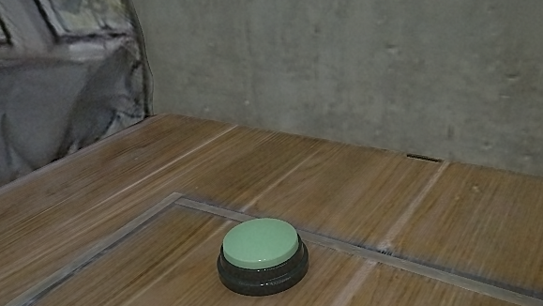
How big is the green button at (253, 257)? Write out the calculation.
Physical span ≈ 8.6 cm
Edge pixels: (216, 263), (307, 250)
Span in pixels = √((307 − 216)² + (263 − 250)²) = 92 px
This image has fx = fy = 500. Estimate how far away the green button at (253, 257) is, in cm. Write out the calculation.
Distance from the camera = focal length × physical span / span in pixels = 500 × 8.6 / 92 = 46.7 cm
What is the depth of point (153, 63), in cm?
86.7
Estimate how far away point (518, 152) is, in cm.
60.7
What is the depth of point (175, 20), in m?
0.797
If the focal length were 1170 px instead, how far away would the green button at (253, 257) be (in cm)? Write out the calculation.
Distance from the camera = focal length × physical span / span in pixels = 1170 × 8.6 / 92 = 109.4 cm
